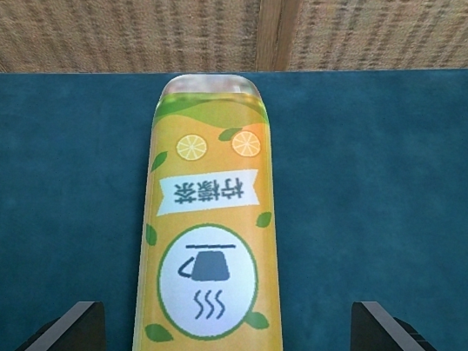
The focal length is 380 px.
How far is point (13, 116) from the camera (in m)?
0.247
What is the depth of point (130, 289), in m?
0.205
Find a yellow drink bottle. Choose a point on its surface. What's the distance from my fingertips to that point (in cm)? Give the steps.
Where the fingertips would meet: at (228, 324), depth ≈ 12.7 cm
Yellow drink bottle: at (191, 179), depth ≈ 16.6 cm
Forward = object depth - fingertip depth = 16.6 - 12.7 = 3.9 cm
Right of the fingertips ≈ -1.7 cm
Down from the fingertips ≈ -5.1 cm
Straight-line distance = √(forward² + right² + down²) = √(3.9² + (-1.7)² + (-5.1)²) = 6.6 cm
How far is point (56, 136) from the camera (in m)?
0.242
